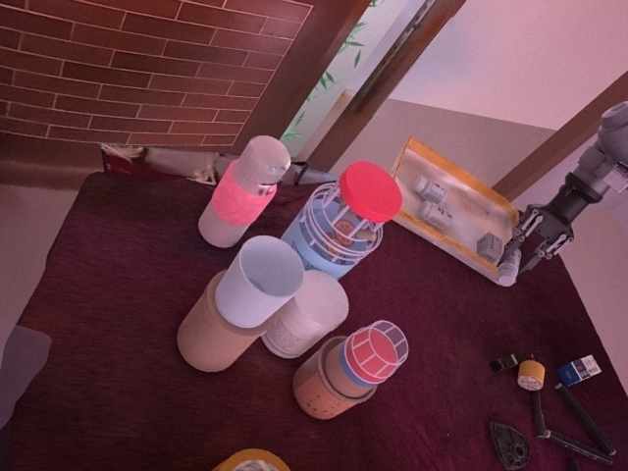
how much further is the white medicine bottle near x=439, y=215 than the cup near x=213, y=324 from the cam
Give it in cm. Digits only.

44.7

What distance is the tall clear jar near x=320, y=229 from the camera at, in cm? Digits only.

73.8

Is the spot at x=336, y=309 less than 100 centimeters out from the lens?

yes

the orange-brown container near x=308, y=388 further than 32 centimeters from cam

yes

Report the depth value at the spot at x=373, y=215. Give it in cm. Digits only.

70.8

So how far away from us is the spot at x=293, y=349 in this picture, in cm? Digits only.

78.7

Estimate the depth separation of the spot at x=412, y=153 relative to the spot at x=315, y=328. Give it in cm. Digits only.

45.7

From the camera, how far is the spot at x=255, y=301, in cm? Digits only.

61.5

